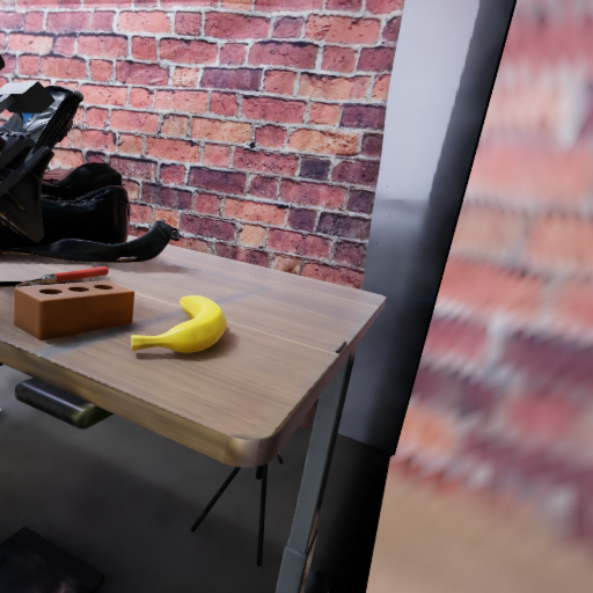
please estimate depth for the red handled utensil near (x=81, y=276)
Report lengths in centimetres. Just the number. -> 56.6
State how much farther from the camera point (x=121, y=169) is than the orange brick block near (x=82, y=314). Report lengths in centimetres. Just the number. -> 79.8
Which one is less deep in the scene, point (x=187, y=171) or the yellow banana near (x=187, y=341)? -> yellow banana near (x=187, y=341)
